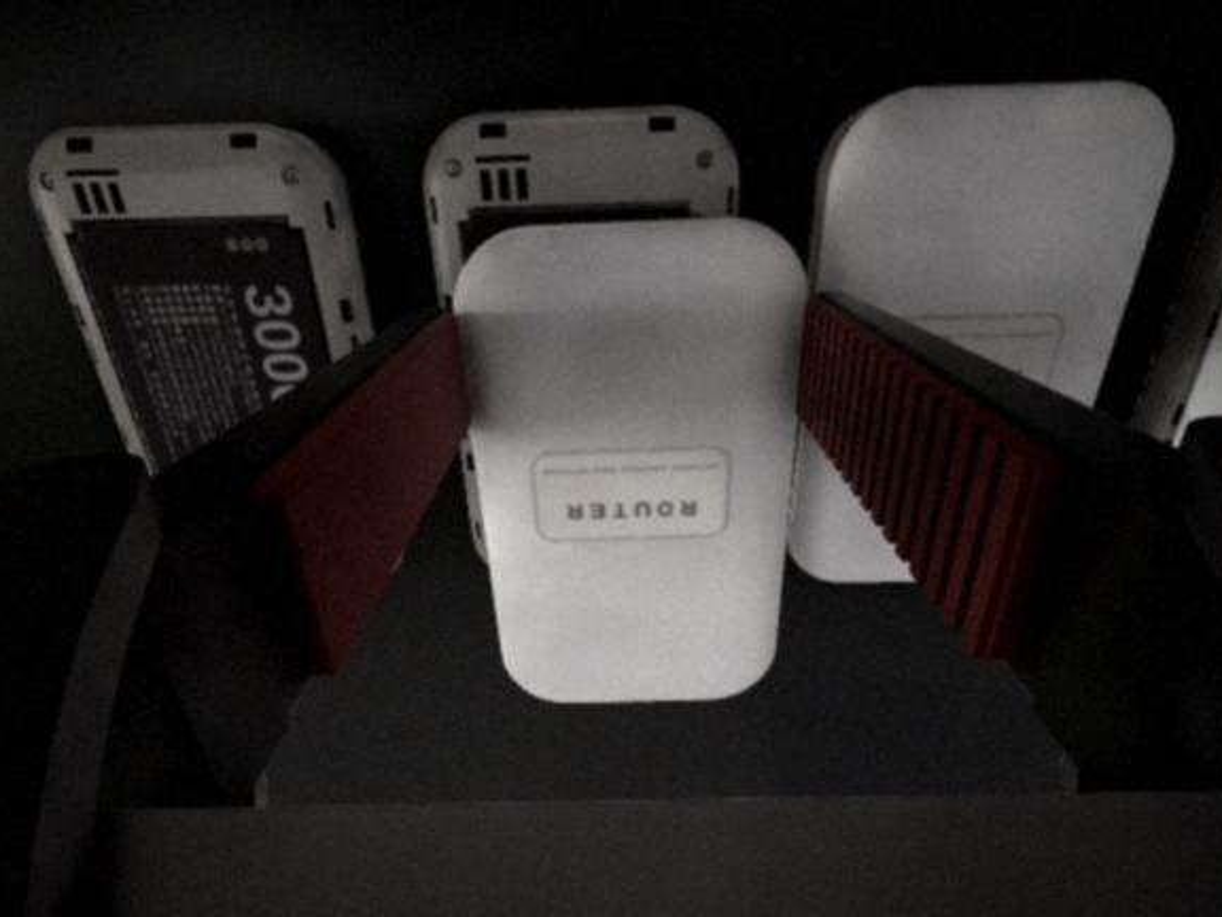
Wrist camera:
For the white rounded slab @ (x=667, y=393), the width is 62 millimeters.
